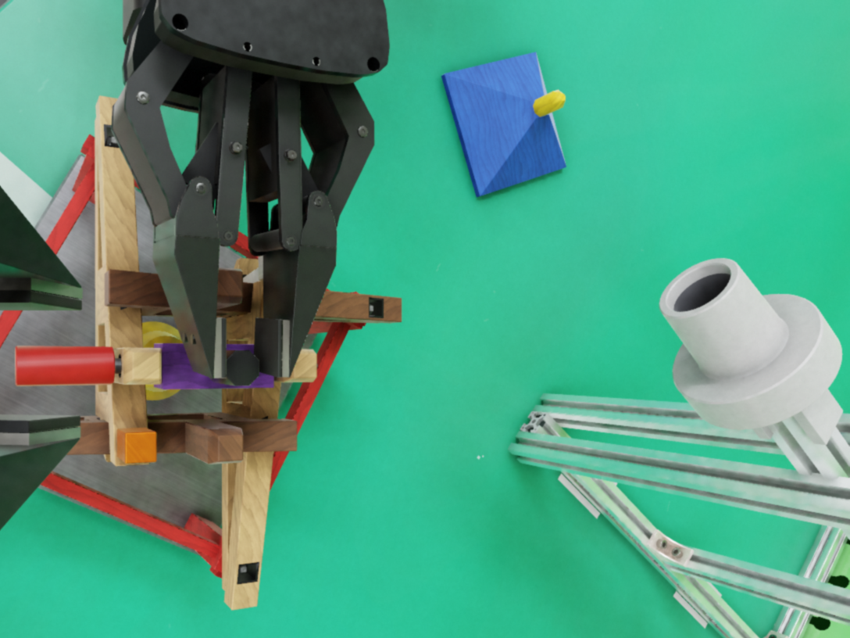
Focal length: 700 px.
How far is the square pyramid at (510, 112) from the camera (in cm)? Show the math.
Physical span ≈ 9.5 cm
Edges: (496, 61), (530, 179)
Span in the image = √((530 - 496)² + (179 - 61)²) = 123 px
Depth = focal length · physical span / span in the image = 700 · 9.5 / 123 = 54.1 cm
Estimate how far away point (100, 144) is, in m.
0.323
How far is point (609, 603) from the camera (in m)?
0.629
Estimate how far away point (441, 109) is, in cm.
54.0
